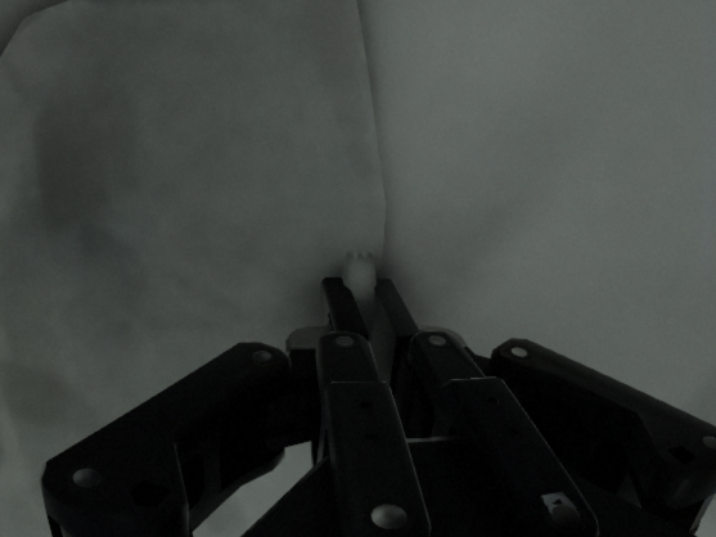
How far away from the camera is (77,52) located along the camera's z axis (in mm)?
130

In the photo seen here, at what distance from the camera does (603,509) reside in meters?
0.088

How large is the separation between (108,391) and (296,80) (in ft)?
0.362

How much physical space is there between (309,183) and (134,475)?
9.7cm

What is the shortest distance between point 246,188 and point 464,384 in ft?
0.270

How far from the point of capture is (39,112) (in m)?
0.132

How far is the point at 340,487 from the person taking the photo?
0.264 feet

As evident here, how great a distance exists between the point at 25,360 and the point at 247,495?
9.0 centimetres

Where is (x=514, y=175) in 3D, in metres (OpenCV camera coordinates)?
(0.047, -0.027, 0.170)

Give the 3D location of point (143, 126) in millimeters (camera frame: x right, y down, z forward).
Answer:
(-55, -37, 143)

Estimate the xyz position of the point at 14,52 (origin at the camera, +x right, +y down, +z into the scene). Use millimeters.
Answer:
(-86, -57, 127)

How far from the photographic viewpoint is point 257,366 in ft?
0.379

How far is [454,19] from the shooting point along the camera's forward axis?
15.1 cm

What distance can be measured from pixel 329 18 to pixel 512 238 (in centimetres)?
8.4

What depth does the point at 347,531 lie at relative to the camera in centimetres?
7.2

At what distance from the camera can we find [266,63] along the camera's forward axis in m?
0.145

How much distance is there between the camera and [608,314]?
0.641 ft
